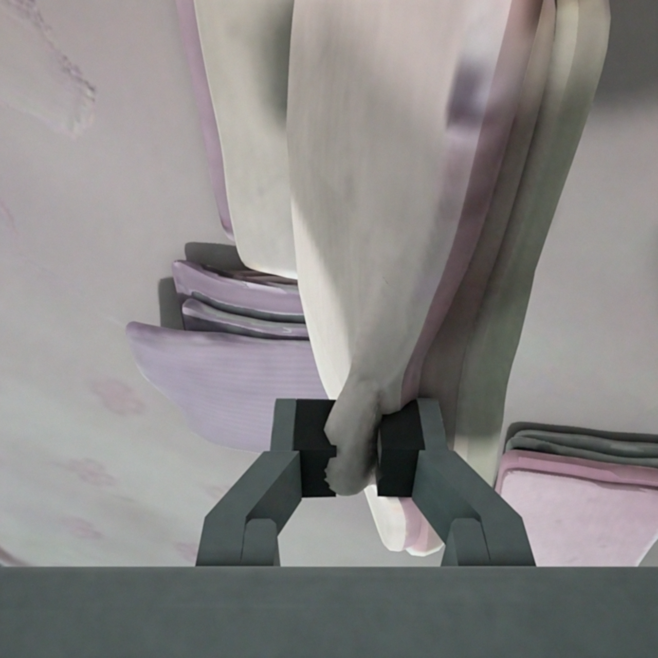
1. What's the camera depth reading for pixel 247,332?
35.7cm
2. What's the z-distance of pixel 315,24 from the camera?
16.1cm
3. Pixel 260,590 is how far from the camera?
8.8cm
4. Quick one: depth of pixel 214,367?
36.9cm
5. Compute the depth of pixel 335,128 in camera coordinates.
15.2cm
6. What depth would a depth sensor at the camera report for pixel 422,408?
12.9cm
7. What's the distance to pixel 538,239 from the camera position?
12.1cm
